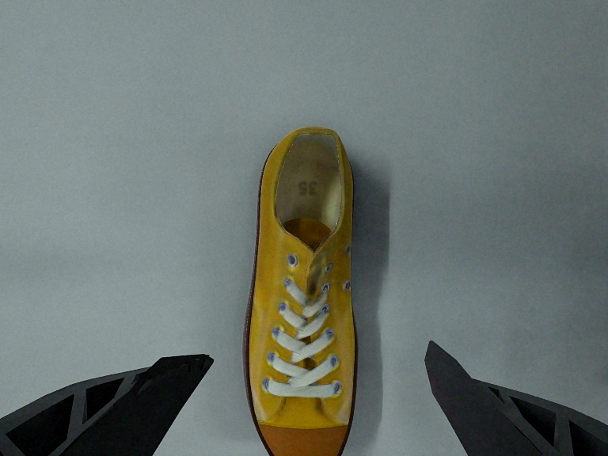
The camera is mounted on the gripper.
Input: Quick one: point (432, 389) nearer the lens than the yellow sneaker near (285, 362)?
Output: Yes.
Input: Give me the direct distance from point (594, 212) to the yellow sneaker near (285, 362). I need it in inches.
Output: 10.5 in.
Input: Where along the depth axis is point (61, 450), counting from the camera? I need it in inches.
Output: 2.4 in.
